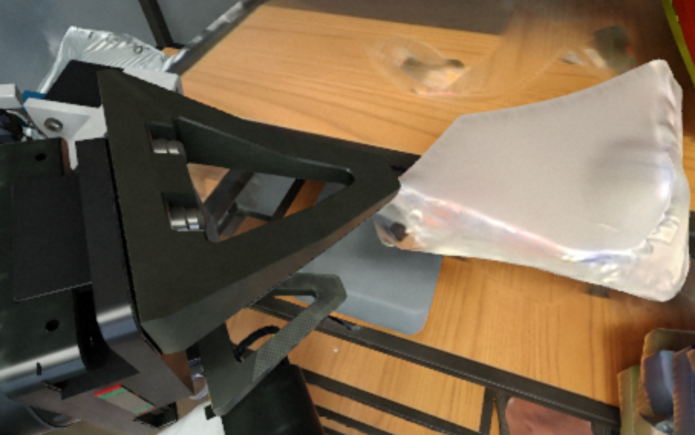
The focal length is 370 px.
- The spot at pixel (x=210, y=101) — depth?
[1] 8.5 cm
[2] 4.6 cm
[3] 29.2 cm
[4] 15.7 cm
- 3
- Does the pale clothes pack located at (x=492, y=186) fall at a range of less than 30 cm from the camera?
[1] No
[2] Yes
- 2
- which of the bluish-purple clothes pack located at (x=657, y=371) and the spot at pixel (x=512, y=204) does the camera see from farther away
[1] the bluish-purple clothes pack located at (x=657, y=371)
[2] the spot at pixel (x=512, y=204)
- 1
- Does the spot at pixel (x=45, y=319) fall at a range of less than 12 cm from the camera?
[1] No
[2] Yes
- 2
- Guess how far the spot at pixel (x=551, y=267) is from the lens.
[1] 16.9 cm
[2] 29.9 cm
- 1
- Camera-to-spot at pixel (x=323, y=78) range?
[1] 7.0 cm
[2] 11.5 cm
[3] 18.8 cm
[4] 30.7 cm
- 4
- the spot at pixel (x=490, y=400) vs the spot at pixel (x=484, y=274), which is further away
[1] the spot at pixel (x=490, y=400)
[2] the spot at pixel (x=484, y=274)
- 1
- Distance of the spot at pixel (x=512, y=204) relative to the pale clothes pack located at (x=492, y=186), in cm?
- 1.4 cm
